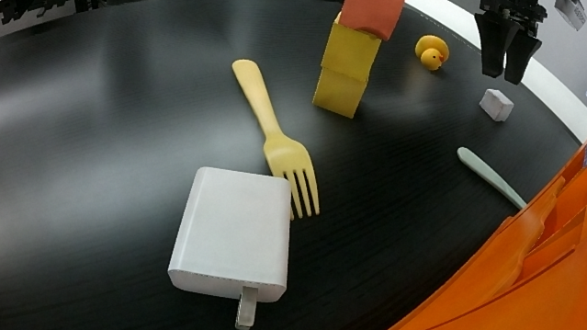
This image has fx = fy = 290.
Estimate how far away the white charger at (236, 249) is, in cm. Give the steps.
Real size ≈ 4.2 cm
Edge pixels: (176, 241), (287, 257)
Size in the image = √((287 − 176)² + (257 − 241)²) = 112 px
Depth = focal length × real size / size in the image = 290 × 4.2 / 112 = 10.9 cm
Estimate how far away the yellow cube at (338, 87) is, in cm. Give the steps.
Real size ≈ 3.3 cm
Edge pixels: (318, 81), (361, 95)
Size in the image = √((361 − 318)² + (95 − 81)²) = 45 px
Depth = focal length × real size / size in the image = 290 × 3.3 / 45 = 21.3 cm
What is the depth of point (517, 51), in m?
0.245
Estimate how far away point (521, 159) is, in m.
0.223
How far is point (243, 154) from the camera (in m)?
0.172
